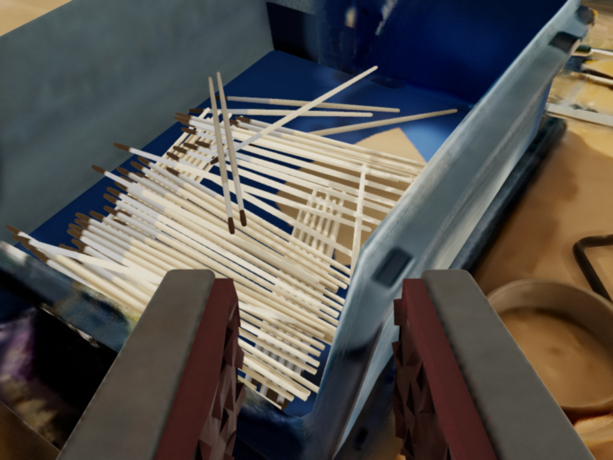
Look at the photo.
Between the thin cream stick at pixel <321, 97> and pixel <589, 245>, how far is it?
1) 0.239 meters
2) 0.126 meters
1)
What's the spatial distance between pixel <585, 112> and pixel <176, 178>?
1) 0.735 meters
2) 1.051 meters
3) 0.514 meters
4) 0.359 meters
4)
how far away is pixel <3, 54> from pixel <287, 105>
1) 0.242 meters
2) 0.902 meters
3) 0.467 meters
1)
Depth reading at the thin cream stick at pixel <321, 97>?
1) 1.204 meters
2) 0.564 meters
2)
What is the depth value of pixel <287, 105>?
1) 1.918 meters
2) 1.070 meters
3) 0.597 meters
3)
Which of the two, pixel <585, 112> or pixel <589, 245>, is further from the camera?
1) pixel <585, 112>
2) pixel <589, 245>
1)
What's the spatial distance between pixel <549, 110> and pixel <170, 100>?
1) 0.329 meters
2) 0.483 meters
1)
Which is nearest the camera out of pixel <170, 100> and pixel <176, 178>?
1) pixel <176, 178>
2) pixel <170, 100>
1)
